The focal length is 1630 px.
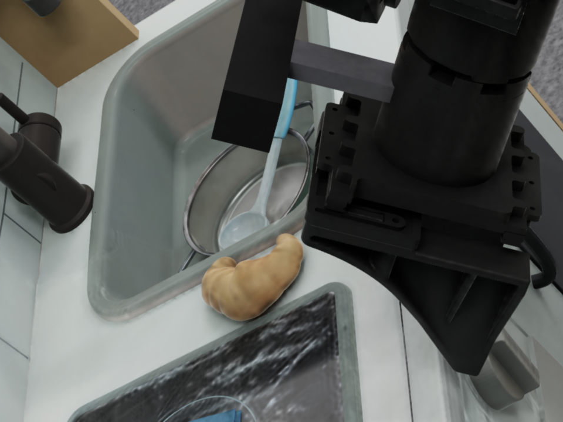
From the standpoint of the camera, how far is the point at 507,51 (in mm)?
662

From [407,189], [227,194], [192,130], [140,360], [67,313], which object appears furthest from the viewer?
[192,130]

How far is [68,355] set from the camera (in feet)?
3.185

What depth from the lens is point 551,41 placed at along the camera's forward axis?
188.5 centimetres

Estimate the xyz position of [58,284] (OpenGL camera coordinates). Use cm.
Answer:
(-14.0, -4.6, -102.1)

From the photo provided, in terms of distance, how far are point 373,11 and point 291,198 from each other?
362 millimetres

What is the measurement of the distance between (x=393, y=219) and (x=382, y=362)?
12.3 centimetres

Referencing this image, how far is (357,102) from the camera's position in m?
0.742

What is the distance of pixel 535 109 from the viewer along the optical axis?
1.172 m

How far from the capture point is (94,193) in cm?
104.9

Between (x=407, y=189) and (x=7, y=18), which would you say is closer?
(x=407, y=189)

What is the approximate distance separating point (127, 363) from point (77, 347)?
52mm

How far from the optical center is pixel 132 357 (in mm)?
931

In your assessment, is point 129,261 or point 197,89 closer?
point 129,261

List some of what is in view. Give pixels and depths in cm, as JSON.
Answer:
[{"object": "tap lever", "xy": [20, 119], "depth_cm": 105.4}, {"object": "croissant", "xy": [225, 292], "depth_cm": 87.9}]

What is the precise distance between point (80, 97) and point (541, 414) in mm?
422

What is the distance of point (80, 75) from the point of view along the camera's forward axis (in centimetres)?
115.9

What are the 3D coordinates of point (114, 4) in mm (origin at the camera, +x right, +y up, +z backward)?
(-266, 328, -2584)
